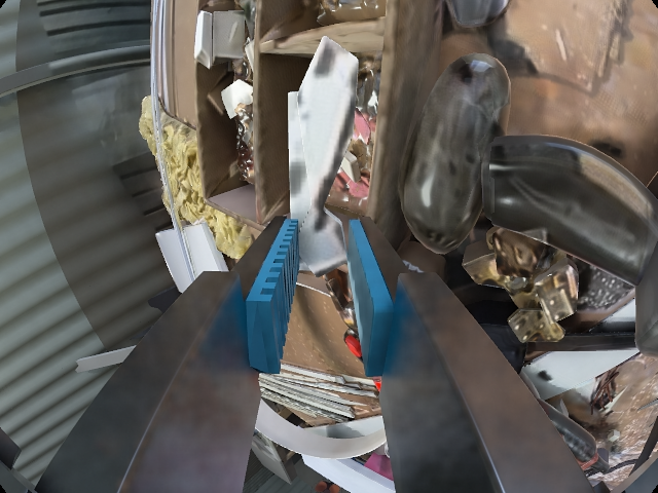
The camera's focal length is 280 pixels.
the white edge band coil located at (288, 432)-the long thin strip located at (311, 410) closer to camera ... The white edge band coil
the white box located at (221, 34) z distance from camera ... 196 millimetres
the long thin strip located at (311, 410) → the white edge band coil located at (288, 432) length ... 190 millimetres
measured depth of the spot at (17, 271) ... 514 millimetres
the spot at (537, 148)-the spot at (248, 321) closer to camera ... The spot at (248, 321)
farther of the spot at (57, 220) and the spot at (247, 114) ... The spot at (57, 220)
